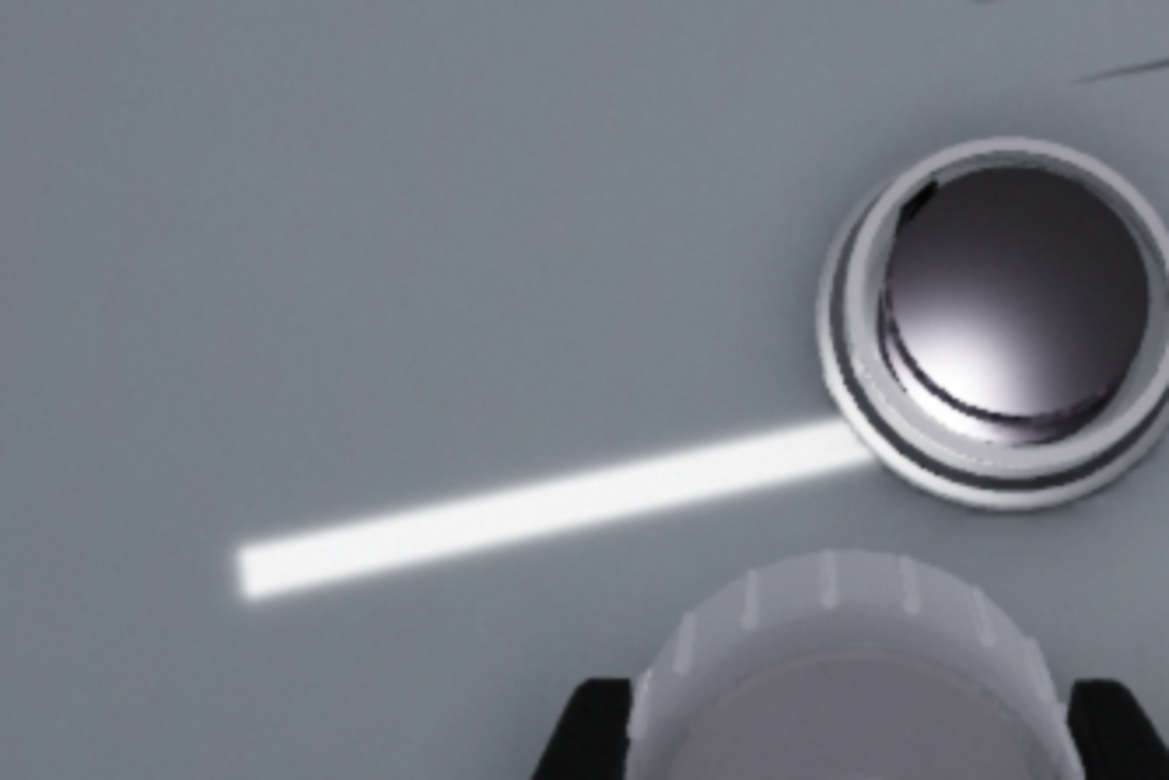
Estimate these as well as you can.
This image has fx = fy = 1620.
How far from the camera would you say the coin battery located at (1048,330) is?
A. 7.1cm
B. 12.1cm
B. 12.1cm
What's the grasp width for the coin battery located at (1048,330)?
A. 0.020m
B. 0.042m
A. 0.020m
